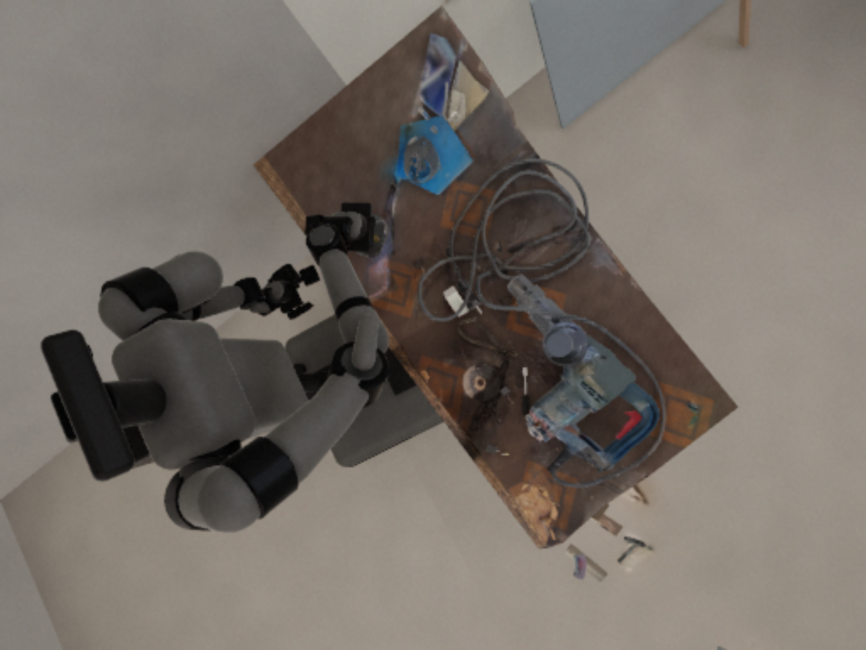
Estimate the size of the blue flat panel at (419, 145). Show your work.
Real span ≈ 17.8 cm
Opposite edges: (405, 123), (447, 186)
Span in the image = √((447 − 405)² + (186 − 123)²) = 76 px
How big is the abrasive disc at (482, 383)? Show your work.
Real span ≈ 8.2 cm
Opposite edges: (482, 364), (482, 401)
Span in the image = 401 − 364 = 37 px
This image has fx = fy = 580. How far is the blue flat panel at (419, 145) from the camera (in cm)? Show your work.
Depth = focal length × real span ÷ span in the image = 580 × 17.8 ÷ 76 = 135.8 cm
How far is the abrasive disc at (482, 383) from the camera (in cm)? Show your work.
Depth = focal length × real span ÷ span in the image = 580 × 8.2 ÷ 37 = 128.5 cm
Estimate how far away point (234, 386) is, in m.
0.869
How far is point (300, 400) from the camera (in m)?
1.131
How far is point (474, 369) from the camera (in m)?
1.300
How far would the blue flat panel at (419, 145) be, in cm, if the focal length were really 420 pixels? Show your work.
Depth = focal length × real span ÷ span in the image = 420 × 17.8 ÷ 76 = 98.4 cm
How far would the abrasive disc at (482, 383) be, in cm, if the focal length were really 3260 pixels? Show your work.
Depth = focal length × real span ÷ span in the image = 3260 × 8.2 ÷ 37 = 722.5 cm
